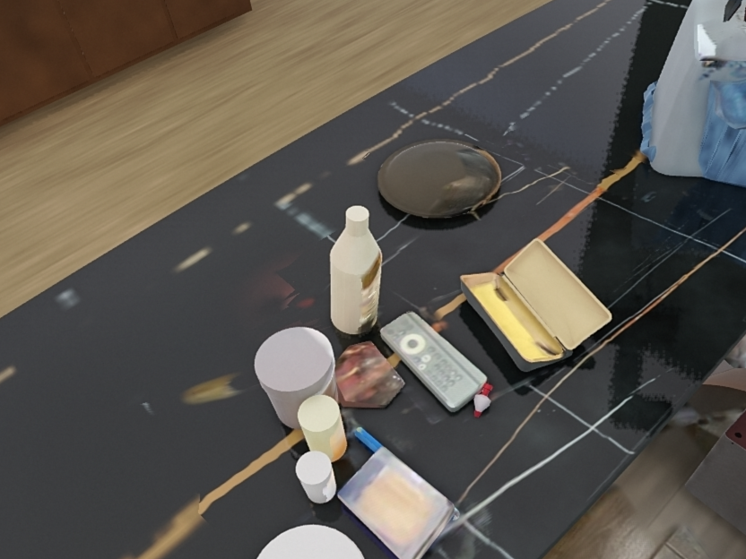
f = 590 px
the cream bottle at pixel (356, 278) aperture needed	63 millimetres
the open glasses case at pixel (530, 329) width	130 millimetres
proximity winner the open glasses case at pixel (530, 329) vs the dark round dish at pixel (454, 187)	the open glasses case
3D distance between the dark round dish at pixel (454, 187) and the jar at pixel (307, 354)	421 millimetres
